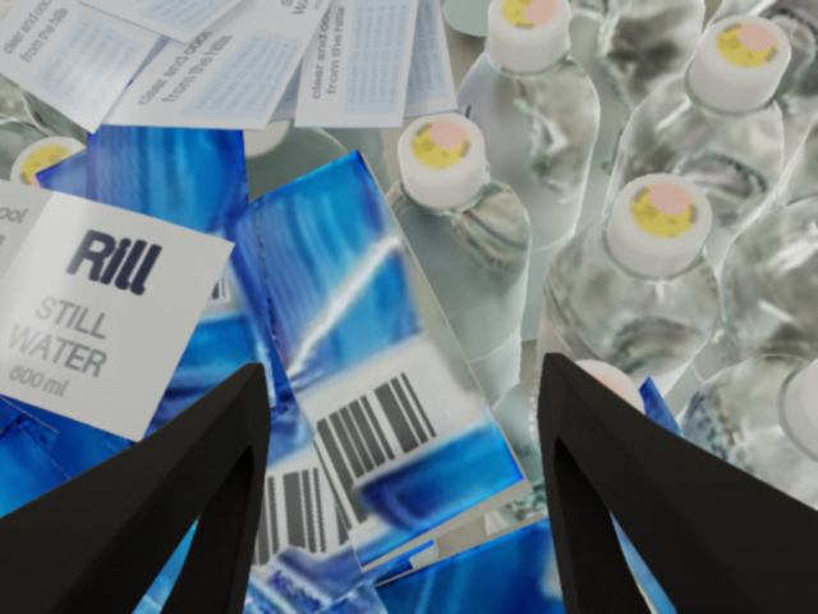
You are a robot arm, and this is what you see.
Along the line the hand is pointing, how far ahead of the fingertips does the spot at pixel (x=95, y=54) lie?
14.3 centimetres
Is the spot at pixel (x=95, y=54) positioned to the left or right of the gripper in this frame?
left
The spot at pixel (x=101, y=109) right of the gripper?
no
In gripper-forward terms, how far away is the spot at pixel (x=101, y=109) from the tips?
12.3 centimetres
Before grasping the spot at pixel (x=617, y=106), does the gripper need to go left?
no
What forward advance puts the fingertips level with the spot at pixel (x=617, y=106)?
21.7 centimetres
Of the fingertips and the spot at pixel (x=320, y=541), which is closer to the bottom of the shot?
the spot at pixel (x=320, y=541)
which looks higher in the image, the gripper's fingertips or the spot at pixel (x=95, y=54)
the spot at pixel (x=95, y=54)
